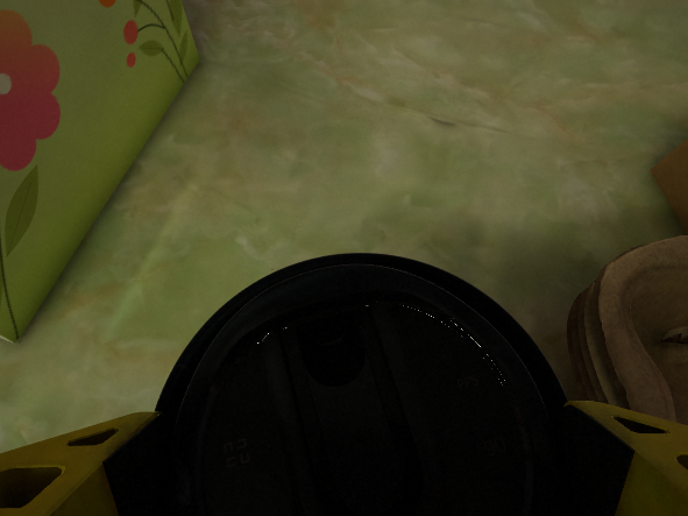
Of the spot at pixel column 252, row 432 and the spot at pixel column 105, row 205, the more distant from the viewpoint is the spot at pixel column 105, row 205.
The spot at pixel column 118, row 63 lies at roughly 26 centimeters from the camera.
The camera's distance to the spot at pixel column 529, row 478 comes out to 9 centimeters.
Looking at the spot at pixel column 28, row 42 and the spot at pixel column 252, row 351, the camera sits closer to the spot at pixel column 252, row 351.
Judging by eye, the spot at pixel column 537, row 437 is 9 centimeters from the camera.
